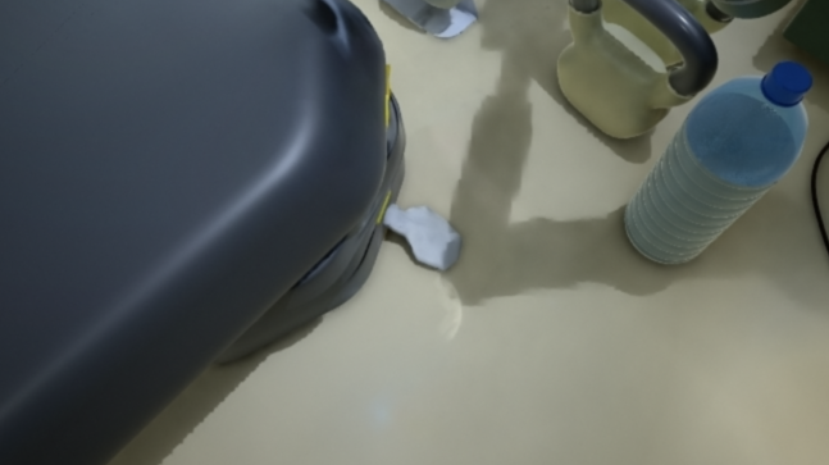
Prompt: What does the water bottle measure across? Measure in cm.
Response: Looks like 9.4 centimetres.

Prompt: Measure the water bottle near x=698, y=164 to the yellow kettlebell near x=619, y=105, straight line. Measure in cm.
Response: That's roughly 21.9 centimetres.

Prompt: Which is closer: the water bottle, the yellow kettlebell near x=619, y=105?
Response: It's the water bottle.

